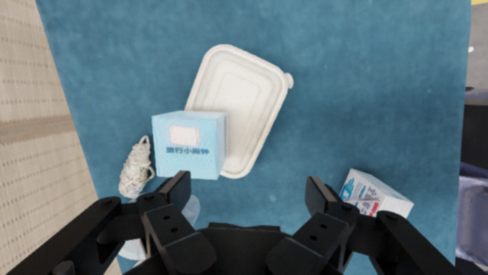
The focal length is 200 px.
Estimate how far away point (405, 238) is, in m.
0.079
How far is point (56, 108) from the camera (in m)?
0.770
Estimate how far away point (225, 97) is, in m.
0.291
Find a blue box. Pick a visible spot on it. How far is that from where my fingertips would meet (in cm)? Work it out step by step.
Where the fingertips would meet: at (247, 182), depth ≈ 15.3 cm
Blue box: at (195, 133), depth ≈ 21.8 cm
Forward = object depth - fingertip depth = 21.8 - 15.3 = 6.5 cm
Right of the fingertips ≈ -5.6 cm
Down from the fingertips ≈ -3.9 cm
Straight-line distance = √(forward² + right² + down²) = √(6.5² + (-5.6)² + (-3.9)²) = 9.4 cm
